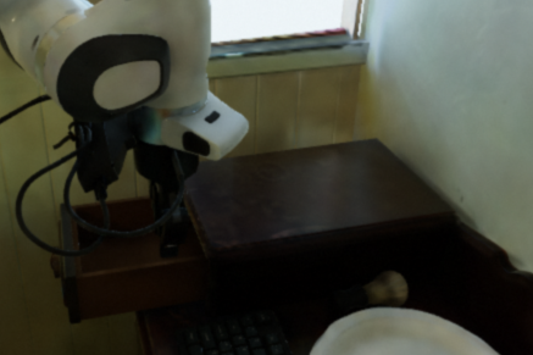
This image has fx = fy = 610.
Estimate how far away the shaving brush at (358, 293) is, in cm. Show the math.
Real size ~ 11.0 cm
Endpoints: (328, 298), (407, 286)
Apparent size = sqrt((407 - 328)**2 + (298 - 286)**2) = 80 px
Depth = focal length * real size / apparent size = 610 * 11.0 / 80 = 83.9 cm
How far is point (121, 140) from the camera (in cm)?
63.8
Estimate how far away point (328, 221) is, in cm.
85.7
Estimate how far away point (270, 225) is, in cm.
85.3
